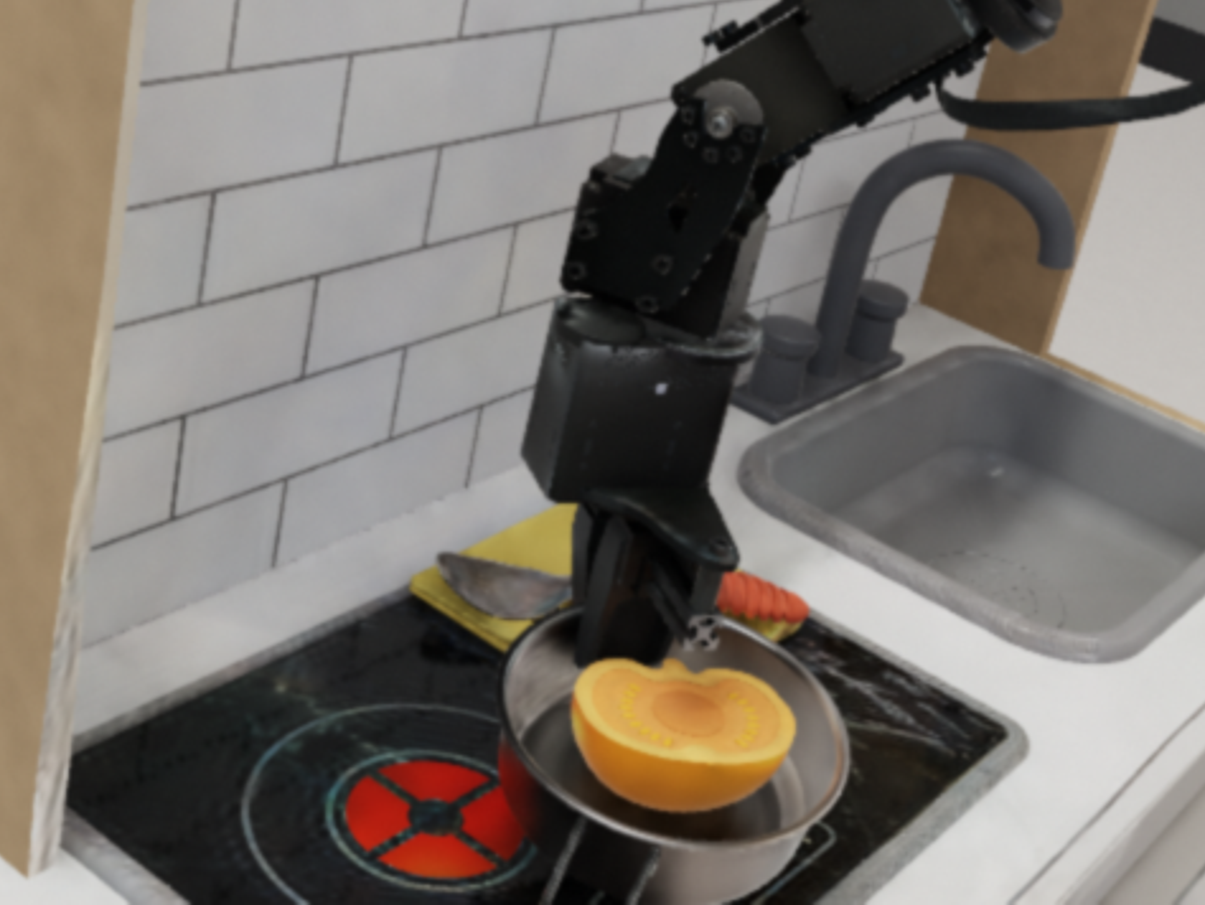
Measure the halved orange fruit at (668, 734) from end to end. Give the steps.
Physical size ~ 6.0 cm
Edge pixels: (574, 734), (795, 734)
Size in the image = 795 - 574 = 221 px
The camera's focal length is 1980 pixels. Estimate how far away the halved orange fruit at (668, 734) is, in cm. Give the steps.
Depth = focal length * physical size / size in the image = 1980 * 6.0 / 221 = 53.8 cm
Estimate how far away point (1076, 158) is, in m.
0.964
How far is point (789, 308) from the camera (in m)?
0.911
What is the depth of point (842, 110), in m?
0.484
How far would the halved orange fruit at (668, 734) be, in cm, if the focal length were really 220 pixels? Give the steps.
Depth = focal length * physical size / size in the image = 220 * 6.0 / 221 = 6.0 cm
